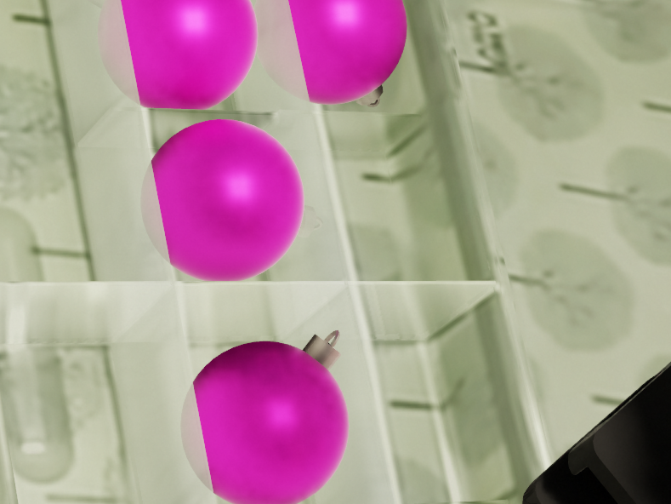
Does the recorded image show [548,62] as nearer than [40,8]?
No

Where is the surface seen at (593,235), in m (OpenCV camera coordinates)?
(0.095, -0.006, 1.061)

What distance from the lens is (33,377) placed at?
0.95 meters

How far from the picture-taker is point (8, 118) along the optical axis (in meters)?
0.99

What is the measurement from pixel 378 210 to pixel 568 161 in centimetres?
7.7

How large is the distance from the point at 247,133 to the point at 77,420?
11.2 centimetres

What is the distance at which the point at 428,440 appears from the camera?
101.5 cm

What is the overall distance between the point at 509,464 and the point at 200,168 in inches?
5.83

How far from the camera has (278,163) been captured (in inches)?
37.98

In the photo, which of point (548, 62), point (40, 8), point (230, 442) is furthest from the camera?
point (548, 62)

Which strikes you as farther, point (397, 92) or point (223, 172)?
point (397, 92)

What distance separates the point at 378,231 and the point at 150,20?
0.413 ft

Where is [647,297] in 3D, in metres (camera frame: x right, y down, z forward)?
(0.115, 0.017, 1.066)

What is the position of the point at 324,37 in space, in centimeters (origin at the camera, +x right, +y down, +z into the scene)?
(-0.4, -7.5, 100.6)

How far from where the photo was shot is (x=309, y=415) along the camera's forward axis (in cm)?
92.9

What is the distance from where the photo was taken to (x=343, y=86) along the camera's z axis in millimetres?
1017

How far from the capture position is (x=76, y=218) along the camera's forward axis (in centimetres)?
98.4

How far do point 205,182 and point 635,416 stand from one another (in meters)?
0.22

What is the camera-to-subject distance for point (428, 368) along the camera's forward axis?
1.03 metres

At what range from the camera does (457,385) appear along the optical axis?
101.4 centimetres

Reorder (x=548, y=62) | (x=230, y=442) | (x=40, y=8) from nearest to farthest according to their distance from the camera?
(x=230, y=442) < (x=40, y=8) < (x=548, y=62)

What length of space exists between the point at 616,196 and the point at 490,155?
0.201ft

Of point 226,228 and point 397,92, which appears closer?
point 226,228
